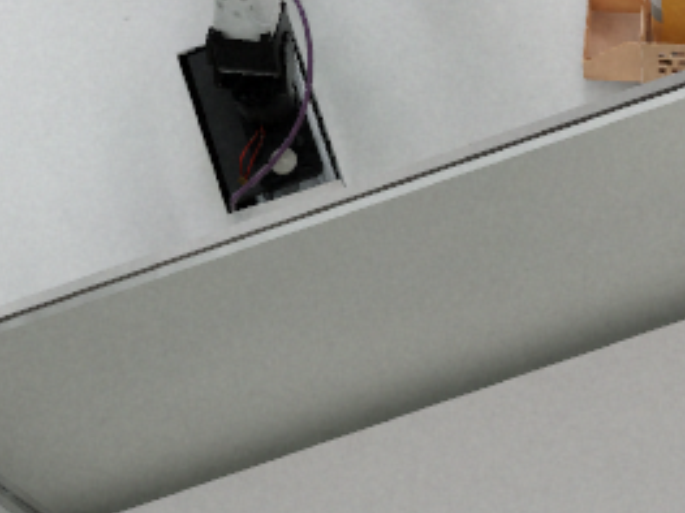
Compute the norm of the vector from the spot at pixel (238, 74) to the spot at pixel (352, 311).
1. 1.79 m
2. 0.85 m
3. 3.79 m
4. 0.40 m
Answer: 4.
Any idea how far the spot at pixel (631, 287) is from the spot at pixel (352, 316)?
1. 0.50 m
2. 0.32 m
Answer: 2.
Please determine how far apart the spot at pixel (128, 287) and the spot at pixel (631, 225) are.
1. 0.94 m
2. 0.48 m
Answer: 2.
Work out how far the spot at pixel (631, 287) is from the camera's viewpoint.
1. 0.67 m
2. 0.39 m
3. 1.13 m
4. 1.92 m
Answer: 4.
